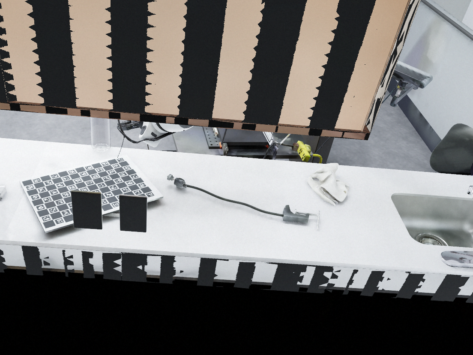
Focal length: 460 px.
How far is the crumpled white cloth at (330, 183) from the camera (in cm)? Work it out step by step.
Physical size ≈ 15.1 cm
Edge pixels: (318, 169), (344, 199)
Size in pixels = √((344 - 318)² + (199 - 169)²) = 40 px
Depth = focal length · physical size / size in pixels = 460 · 15.1 / 40 = 173.7 cm
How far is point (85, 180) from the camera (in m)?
1.56
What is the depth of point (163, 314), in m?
1.38
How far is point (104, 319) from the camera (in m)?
1.40
